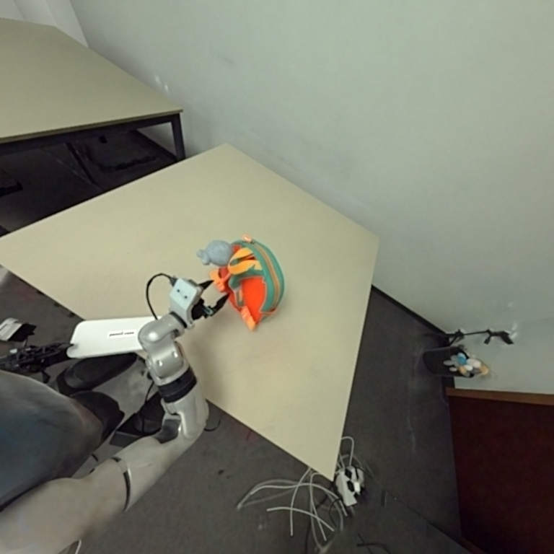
Input: What's farther from the viewpoint: pixel (213, 109) or the white pencil case located at (99, 340)?
Output: pixel (213, 109)
Input: Is pixel (289, 188) in front of pixel (451, 238), as seen from the camera?
Output: yes
Input: Check whether the distance from the camera to pixel (81, 345) exceeds 30 cm.
Output: yes
Input: Which has the larger distance to the camera, pixel (401, 197) or pixel (518, 62)?
Output: pixel (401, 197)
Input: Estimate depth: pixel (490, 23). (Unit: centimeters) Leave out the unit.
Output: 68.0
